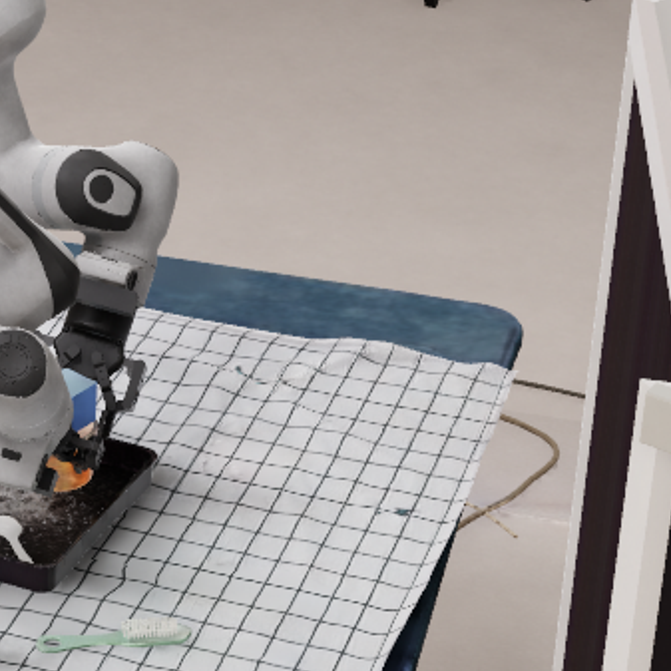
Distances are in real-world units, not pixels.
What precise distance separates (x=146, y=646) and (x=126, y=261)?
0.475 m

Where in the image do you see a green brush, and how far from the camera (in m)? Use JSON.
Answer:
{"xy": [128, 638], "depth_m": 3.059}

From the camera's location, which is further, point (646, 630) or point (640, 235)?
point (640, 235)

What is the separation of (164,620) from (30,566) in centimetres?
15.9

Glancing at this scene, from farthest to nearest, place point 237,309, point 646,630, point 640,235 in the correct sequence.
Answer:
point 237,309, point 640,235, point 646,630

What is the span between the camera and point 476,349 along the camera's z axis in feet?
12.056

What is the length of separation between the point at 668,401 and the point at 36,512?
1.900 m

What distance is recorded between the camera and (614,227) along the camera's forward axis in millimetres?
1992

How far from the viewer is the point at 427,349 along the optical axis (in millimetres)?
3667

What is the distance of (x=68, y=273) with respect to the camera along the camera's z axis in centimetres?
300.4

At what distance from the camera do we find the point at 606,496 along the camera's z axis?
1935 mm

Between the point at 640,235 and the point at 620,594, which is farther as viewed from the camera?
the point at 640,235

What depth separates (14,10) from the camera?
10.372ft

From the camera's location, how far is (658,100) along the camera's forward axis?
5.789ft

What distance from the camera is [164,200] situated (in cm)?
331.8

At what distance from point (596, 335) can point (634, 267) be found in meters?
0.187

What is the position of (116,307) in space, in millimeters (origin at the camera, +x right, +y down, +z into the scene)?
(-245, -31, 3242)

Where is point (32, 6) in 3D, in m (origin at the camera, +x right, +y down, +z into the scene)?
(-0.332, -0.360, 3.177)
